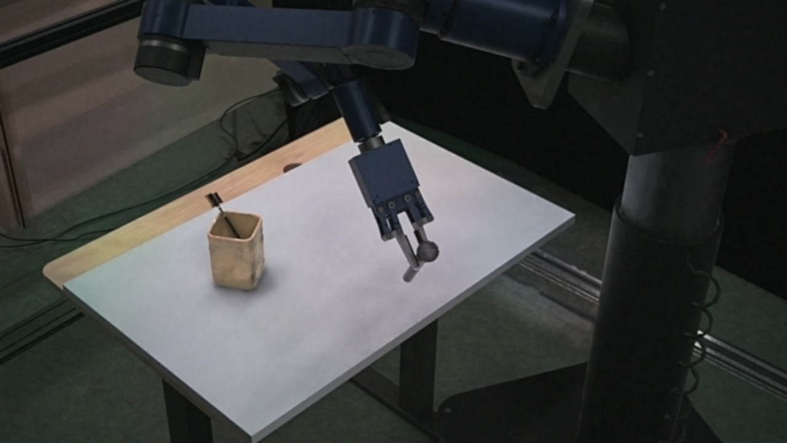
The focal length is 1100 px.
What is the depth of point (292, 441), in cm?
254.0
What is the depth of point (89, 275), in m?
1.93
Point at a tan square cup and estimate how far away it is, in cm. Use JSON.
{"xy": [240, 270], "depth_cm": 187.9}
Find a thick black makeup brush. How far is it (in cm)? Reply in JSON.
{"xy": [431, 249], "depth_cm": 167.3}
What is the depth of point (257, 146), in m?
3.57
